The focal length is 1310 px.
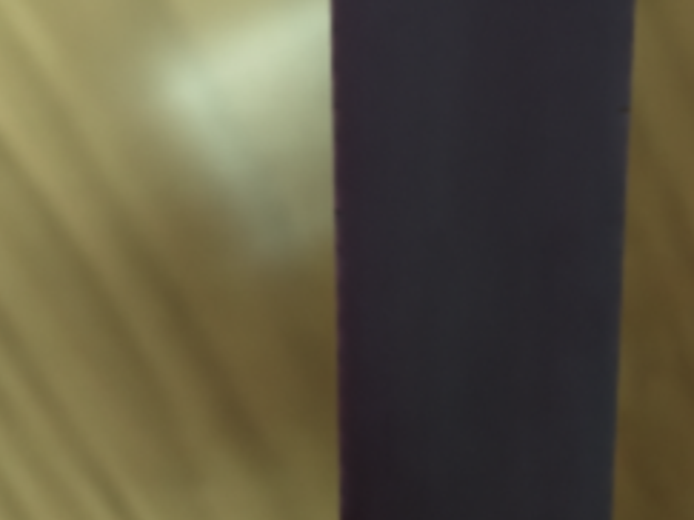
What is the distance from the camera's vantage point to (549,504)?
0.063 metres

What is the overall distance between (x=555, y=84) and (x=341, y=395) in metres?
0.019

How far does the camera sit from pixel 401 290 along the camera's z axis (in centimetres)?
6.3

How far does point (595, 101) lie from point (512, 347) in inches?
0.48

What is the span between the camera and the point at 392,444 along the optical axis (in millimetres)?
64

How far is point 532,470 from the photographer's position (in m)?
0.063

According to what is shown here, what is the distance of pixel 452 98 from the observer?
0.203ft

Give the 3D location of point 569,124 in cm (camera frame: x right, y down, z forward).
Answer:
(1.0, -0.6, 6.1)

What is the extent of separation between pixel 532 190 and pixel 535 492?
0.015 metres

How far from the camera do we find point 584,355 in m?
0.062

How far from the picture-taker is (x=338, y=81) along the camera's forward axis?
2.55 inches

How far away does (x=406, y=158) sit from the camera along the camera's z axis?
6.2 cm

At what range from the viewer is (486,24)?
6.1cm

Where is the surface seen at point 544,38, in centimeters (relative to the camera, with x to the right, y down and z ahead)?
(0.9, -1.0, 6.1)

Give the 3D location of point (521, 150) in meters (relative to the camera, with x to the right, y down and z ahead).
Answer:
(0.008, -0.005, 0.062)
